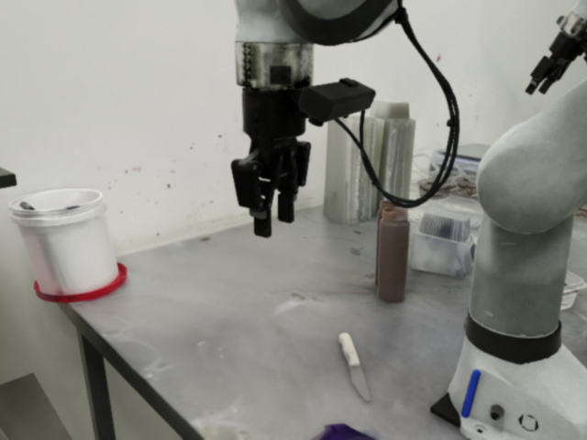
Prompt: Compute the depth of the open brown bottle near [394, 222] in camera coordinates.
1: 91.1 centimetres
2: 43.2 centimetres
3: 191.9 centimetres
Response: 1

Prompt: Can you tell how far the white handled knife near [362, 388] is from the camera?
1: 14.6 centimetres
2: 32.0 centimetres
3: 70.1 centimetres
Response: 3

Prompt: distance from camera to the surface at [460, 225]?
1: 36.3 centimetres
2: 21.2 centimetres
3: 106.0 centimetres
4: 62.0 centimetres
Response: 3

Prompt: How do the white plastic bucket near [48, 233] and the clear plastic container near [426, 231] compare, which is closer to the camera?
1: the white plastic bucket
2: the clear plastic container
Response: 1

